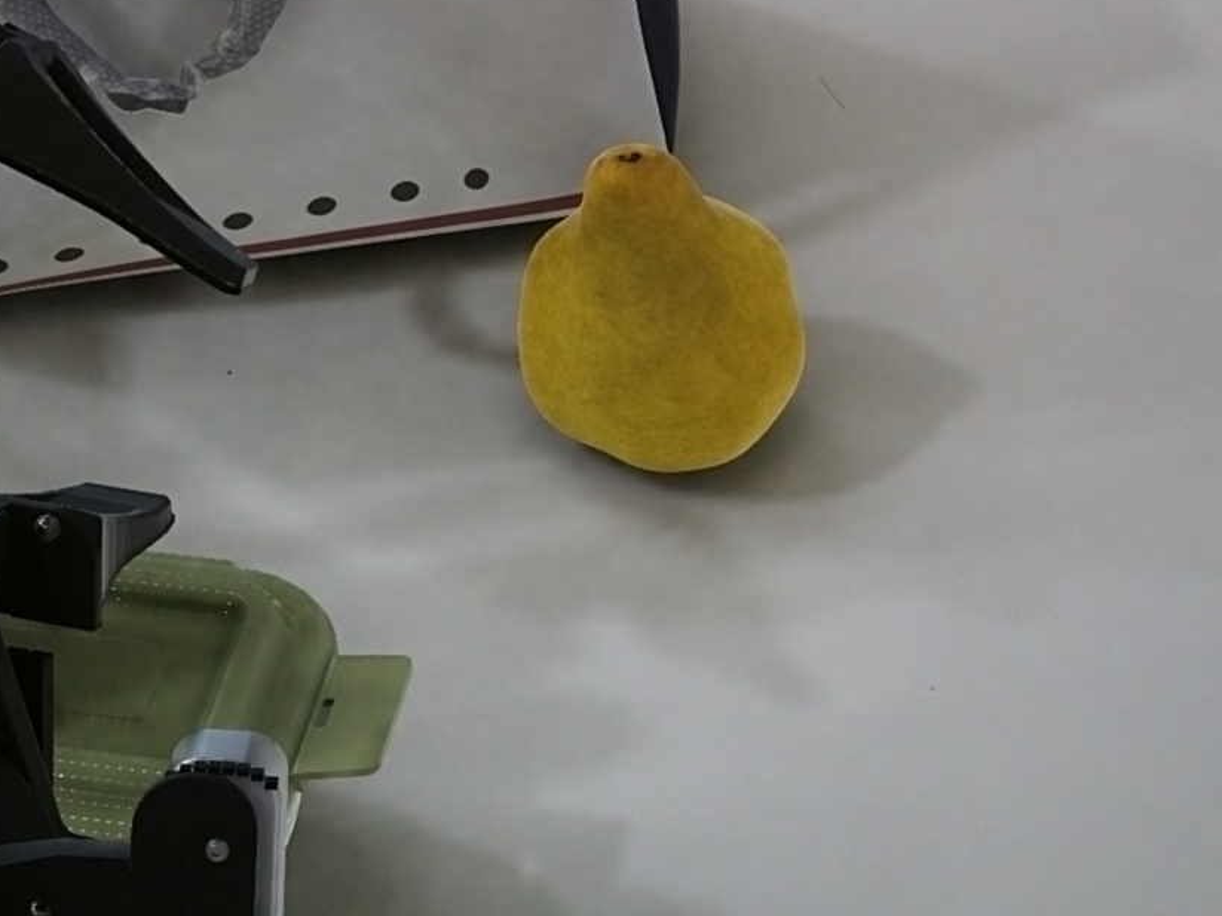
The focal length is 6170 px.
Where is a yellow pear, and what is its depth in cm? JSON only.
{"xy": [713, 343], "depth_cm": 151.4}
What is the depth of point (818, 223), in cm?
163.8
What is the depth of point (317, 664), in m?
1.408
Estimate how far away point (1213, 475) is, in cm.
154.8
